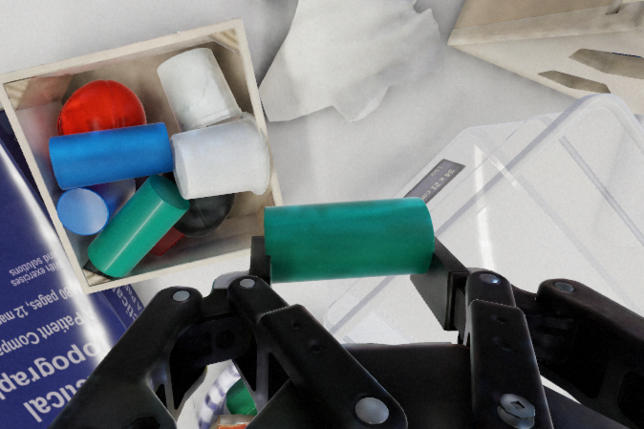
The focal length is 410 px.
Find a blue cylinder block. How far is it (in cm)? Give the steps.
Location: (68, 153)
Opposite edges: (106, 130), (115, 181)
Size in pixels = sqrt((115 - 106)^2 + (181 - 130)^2) = 52 px
Physical size ≈ 2.8 cm
Depth = focal length * physical size / size in pixels = 410 * 2.8 / 52 = 22.1 cm
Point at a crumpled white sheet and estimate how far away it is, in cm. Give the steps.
Location: (362, 38)
Opposite edges: (280, 46), (441, 46)
Size in pixels = 441 - 280 = 161 px
Physical size ≈ 9.8 cm
Depth = focal length * physical size / size in pixels = 410 * 9.8 / 161 = 25.0 cm
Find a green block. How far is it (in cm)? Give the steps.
Location: (139, 239)
Opposite edges: (119, 211), (155, 244)
Size in pixels = sqrt((155 - 119)^2 + (244 - 211)^2) = 49 px
Physical size ≈ 2.8 cm
Depth = focal length * physical size / size in pixels = 410 * 2.8 / 49 = 23.4 cm
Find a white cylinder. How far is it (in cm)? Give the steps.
Location: (219, 160)
Opposite edges: (217, 125), (224, 193)
Size in pixels = sqrt((224 - 217)^2 + (193 - 125)^2) = 68 px
Physical size ≈ 3.9 cm
Depth = focal length * physical size / size in pixels = 410 * 3.9 / 68 = 23.5 cm
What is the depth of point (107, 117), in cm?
23.6
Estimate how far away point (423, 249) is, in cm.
14.4
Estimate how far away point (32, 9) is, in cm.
25.4
